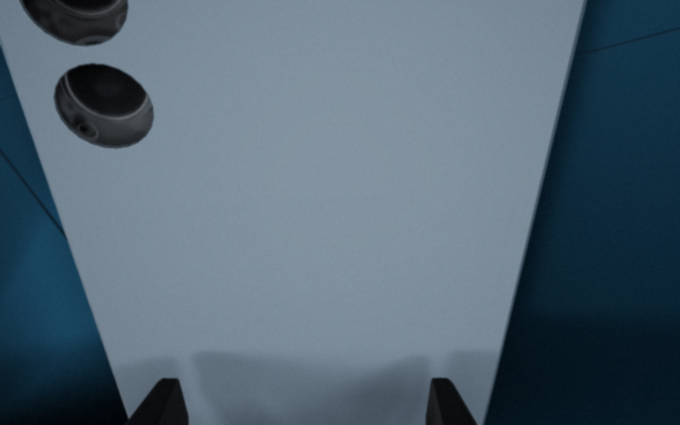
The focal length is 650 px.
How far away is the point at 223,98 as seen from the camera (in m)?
0.088

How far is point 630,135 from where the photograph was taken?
0.369ft

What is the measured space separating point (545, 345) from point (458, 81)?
84 mm

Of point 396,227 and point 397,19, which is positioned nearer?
point 397,19

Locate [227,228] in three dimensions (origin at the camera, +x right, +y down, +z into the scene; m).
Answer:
(-0.018, 0.003, 0.103)

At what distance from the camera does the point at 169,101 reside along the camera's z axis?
88mm

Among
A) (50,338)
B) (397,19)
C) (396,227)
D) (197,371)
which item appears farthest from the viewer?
(50,338)

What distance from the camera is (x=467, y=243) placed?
10.5cm

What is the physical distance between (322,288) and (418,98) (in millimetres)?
39

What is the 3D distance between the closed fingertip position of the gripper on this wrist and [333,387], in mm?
12

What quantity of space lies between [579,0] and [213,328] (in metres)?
0.080

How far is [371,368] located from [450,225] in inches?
1.50

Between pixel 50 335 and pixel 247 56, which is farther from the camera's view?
pixel 50 335

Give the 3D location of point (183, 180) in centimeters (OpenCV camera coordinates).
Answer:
(-2.3, -0.5, 9.7)

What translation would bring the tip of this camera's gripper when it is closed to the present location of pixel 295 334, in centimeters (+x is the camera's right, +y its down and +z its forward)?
(-0.2, -1.1, 0.1)

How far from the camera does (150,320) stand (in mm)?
116

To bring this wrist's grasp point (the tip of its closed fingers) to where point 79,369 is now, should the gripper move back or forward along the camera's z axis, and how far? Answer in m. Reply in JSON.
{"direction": "forward", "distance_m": 0.035}

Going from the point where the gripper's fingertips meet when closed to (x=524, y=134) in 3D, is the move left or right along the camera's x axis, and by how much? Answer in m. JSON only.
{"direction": "right", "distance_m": 0.032}

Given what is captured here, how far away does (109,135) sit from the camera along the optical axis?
10.2 centimetres

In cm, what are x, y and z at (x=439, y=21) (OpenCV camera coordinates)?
(1.3, -2.4, 8.1)

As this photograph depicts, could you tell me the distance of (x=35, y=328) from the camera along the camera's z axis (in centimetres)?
14.4

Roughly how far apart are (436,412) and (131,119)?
67 mm

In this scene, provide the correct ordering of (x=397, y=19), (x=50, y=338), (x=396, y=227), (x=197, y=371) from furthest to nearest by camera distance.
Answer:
(x=50, y=338) → (x=197, y=371) → (x=396, y=227) → (x=397, y=19)

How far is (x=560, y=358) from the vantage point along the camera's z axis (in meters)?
0.151

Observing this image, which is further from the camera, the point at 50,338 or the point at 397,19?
the point at 50,338

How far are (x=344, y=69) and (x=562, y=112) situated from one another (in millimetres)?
44

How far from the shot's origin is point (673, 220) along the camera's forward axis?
0.410 ft
